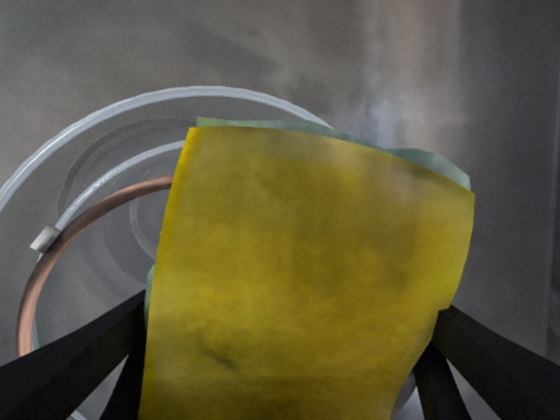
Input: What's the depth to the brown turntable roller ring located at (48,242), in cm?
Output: 17.4 cm
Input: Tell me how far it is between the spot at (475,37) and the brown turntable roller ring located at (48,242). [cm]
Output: 22.5 cm
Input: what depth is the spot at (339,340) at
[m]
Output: 0.082 m
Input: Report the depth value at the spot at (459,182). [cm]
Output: 10.0 cm
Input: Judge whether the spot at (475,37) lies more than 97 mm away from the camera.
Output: Yes
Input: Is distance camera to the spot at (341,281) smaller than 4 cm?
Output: No
